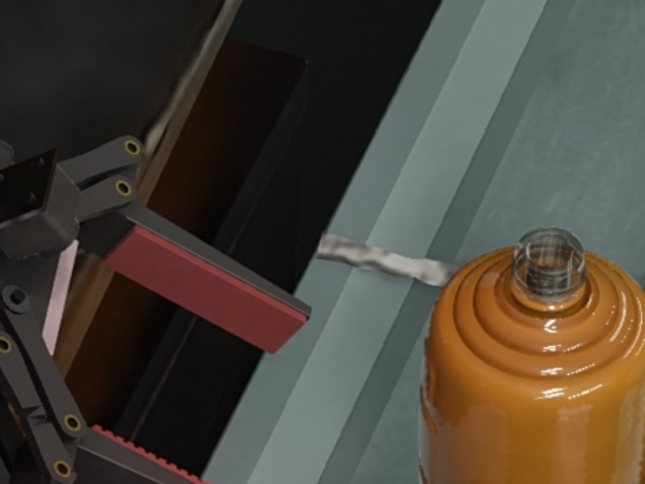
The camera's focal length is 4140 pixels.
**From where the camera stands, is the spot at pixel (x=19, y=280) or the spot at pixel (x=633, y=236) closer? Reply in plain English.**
Pretty sure it's the spot at pixel (x=19, y=280).

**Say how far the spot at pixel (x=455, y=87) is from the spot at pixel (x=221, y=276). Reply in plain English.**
~0.43 m

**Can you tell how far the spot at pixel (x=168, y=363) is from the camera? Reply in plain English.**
About 2.15 m from the camera.

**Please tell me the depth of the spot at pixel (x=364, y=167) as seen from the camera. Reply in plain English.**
Estimated at 1.77 m.

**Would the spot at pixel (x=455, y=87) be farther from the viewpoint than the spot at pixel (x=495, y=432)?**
yes

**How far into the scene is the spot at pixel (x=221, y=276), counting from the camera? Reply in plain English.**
Around 1.40 m.

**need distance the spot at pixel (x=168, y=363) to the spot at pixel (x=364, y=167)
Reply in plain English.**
My estimate is 0.41 m.

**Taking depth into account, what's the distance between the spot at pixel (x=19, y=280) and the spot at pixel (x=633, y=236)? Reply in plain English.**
It's about 0.48 m.

